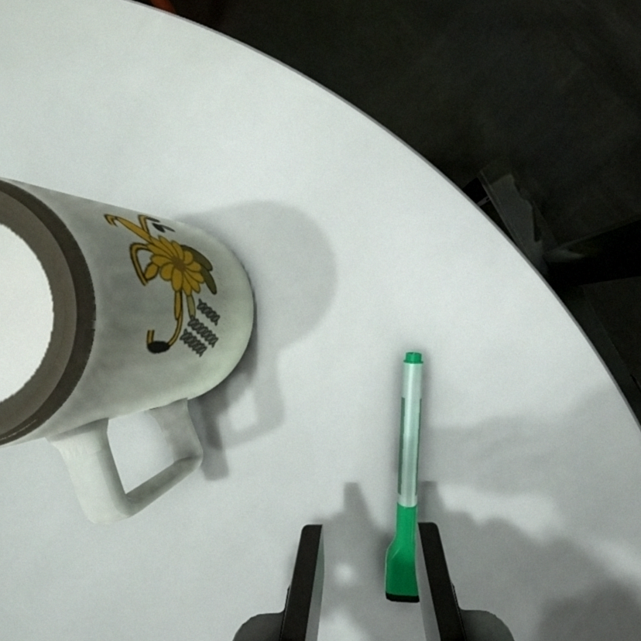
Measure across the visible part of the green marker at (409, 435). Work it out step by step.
Physical span ≈ 7.6 cm
Edges: (406, 506), (413, 352)
Apparent span = √((413 - 406)² + (506 - 352)²) = 154 px
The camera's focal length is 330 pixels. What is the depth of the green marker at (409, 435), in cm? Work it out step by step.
Depth = focal length × physical span / apparent span = 330 × 7.6 / 154 = 16.3 cm
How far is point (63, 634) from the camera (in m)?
0.178
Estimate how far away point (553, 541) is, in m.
0.171
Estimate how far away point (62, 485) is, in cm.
17.8
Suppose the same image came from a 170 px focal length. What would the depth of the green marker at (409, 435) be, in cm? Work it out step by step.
Depth = focal length × physical span / apparent span = 170 × 7.6 / 154 = 8.4 cm
